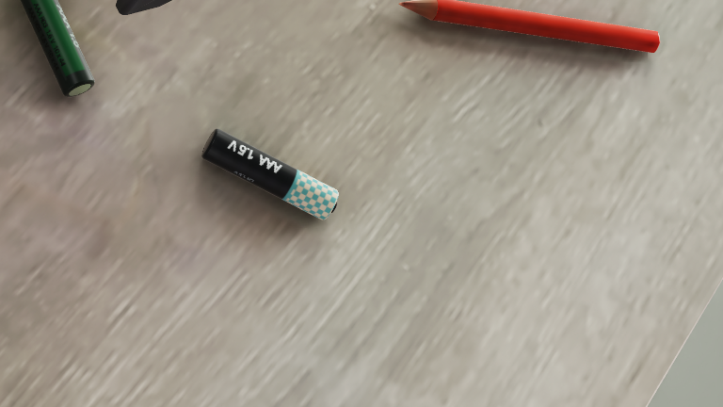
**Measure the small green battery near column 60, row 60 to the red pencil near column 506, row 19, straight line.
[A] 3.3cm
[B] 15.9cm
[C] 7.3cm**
B

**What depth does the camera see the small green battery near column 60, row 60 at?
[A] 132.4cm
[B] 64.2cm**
B

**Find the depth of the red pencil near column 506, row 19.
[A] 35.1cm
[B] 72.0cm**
B

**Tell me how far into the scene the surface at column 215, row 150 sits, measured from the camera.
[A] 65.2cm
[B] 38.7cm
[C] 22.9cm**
A

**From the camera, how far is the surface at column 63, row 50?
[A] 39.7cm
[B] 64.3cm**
B

